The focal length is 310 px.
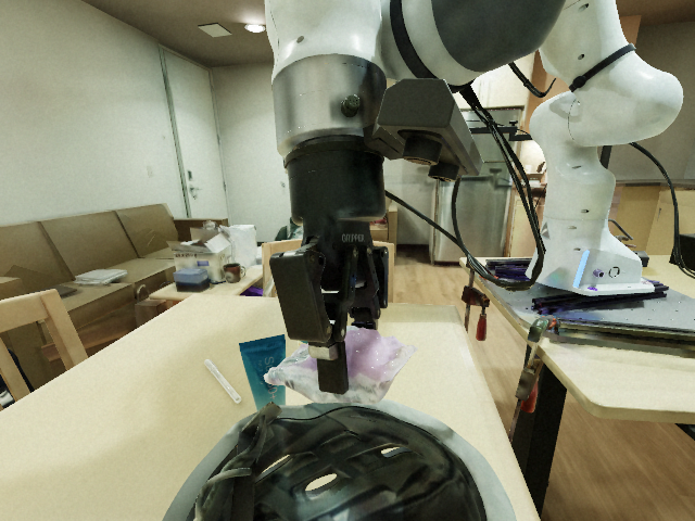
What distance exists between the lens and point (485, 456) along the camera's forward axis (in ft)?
1.26

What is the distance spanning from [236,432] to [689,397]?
1.825 ft

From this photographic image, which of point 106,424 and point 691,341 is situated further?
point 691,341

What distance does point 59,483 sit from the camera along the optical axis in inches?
14.38

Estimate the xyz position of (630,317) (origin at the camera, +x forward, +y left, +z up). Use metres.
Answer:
(0.587, -0.534, -0.108)

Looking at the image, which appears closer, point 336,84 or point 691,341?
point 336,84

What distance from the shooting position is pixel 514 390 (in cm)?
160.2

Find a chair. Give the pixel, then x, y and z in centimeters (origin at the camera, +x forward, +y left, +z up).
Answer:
[63,341], at (71.7, 65.5, -18.7)

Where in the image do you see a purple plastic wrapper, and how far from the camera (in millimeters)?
(364, 360), 224 millimeters

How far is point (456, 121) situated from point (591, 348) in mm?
543

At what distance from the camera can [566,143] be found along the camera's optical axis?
2.018 ft

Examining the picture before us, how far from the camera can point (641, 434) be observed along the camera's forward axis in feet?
4.34

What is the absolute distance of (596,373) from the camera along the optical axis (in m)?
0.45

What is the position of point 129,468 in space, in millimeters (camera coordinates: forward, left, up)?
(382, 267, -255)

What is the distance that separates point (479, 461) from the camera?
242mm

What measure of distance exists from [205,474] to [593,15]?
2.584ft

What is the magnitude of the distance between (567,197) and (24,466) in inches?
37.06

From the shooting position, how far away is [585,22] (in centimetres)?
49.5

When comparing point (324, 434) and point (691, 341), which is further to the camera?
point (691, 341)
